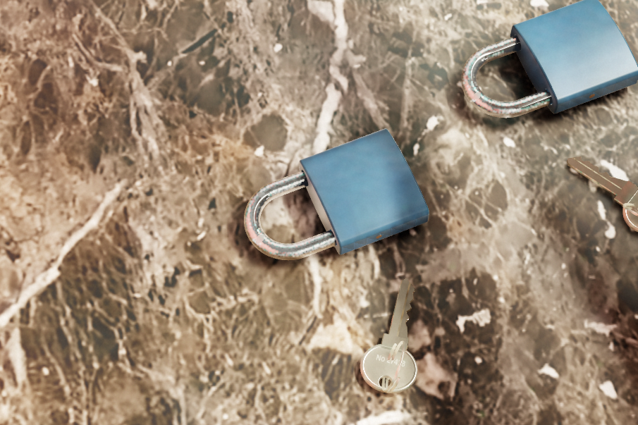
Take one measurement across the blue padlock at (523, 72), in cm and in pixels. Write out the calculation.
Physical size: about 6.2 cm
Opposite edges: (465, 94), (623, 36)
Size in pixels = sqrt((623 - 465)^2 + (94 - 36)^2) = 168 px
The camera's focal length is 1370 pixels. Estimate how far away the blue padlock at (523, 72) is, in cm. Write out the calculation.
Depth = focal length * physical size / size in pixels = 1370 * 6.2 / 168 = 50.6 cm
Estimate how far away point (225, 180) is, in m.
0.500
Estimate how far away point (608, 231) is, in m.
0.487
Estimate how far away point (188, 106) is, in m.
0.514
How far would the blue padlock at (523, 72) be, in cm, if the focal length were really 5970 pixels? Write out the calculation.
Depth = focal length * physical size / size in pixels = 5970 * 6.2 / 168 = 220.3 cm
